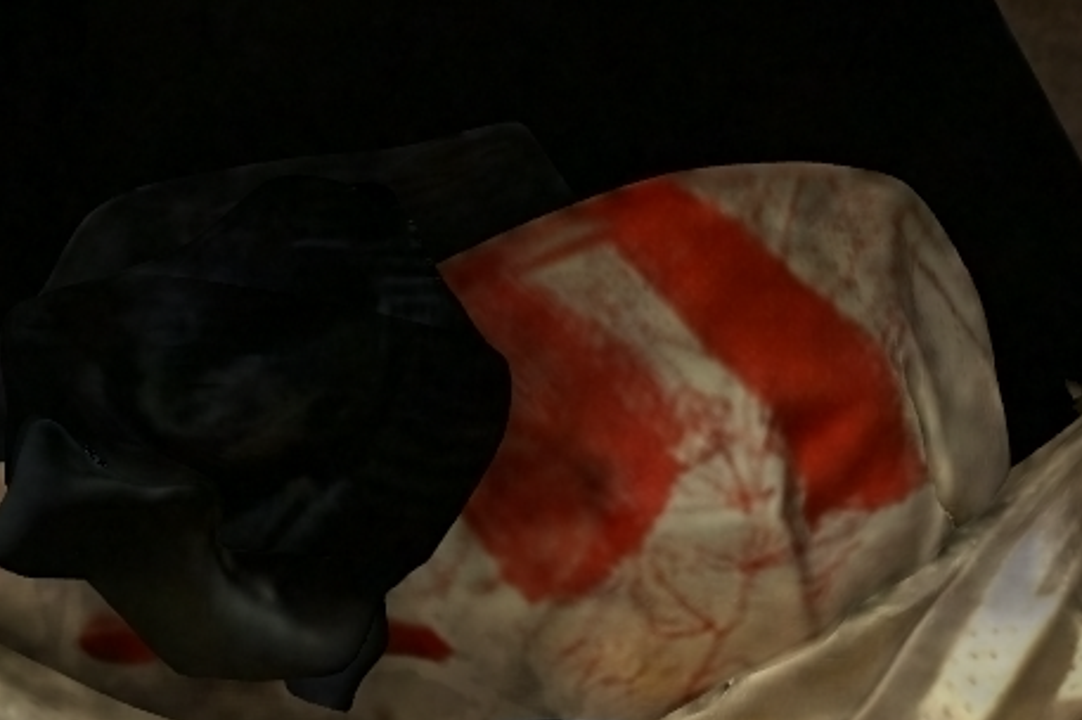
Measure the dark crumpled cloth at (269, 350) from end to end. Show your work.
Real size ≈ 8.5 cm
Edge pixels: (120, 615), (365, 182)
Apparent size = √((365 - 120)² + (615 - 182)²) = 498 px
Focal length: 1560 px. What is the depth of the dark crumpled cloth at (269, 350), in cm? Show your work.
Distance from the camera = focal length × real size / apparent size = 1560 × 8.5 / 498 = 26.6 cm
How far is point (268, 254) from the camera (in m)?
0.250
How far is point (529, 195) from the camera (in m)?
0.308
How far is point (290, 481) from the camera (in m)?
0.249
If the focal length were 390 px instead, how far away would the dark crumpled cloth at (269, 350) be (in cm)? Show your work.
Distance from the camera = focal length × real size / apparent size = 390 × 8.5 / 498 = 6.7 cm
